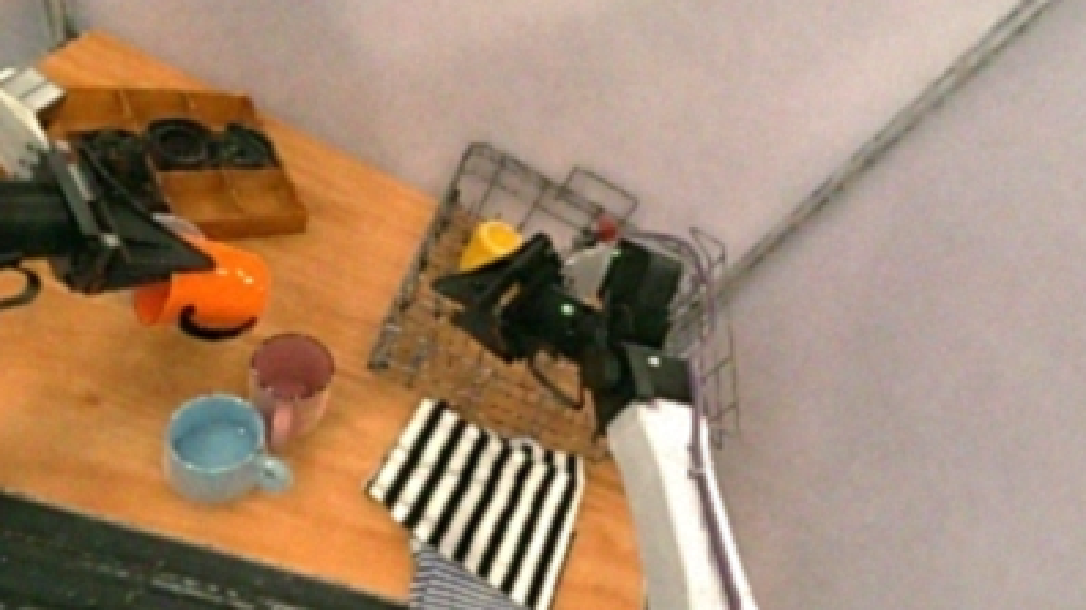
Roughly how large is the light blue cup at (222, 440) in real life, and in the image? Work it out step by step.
Real size ≈ 11.9 cm
Opposite edges: (214, 394), (232, 497)
Size in pixels = √((232 - 214)² + (497 - 394)²) = 105 px
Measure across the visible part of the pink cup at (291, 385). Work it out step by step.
Real size ≈ 12.9 cm
Opposite edges: (291, 334), (291, 437)
Size in pixels = 437 - 334 = 103 px
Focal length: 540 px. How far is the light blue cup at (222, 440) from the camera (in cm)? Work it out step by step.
Distance = focal length · real size / size in pixels = 540 · 11.9 / 105 = 61.2 cm
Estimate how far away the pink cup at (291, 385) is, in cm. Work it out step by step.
Distance = focal length · real size / size in pixels = 540 · 12.9 / 103 = 67.6 cm
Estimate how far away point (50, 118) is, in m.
0.42
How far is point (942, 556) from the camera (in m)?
0.53
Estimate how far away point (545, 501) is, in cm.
80.2
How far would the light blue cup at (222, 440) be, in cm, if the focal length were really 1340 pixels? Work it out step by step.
Distance = focal length · real size / size in pixels = 1340 · 11.9 / 105 = 151.9 cm
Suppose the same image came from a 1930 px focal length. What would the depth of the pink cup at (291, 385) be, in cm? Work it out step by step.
Distance = focal length · real size / size in pixels = 1930 · 12.9 / 103 = 241.7 cm
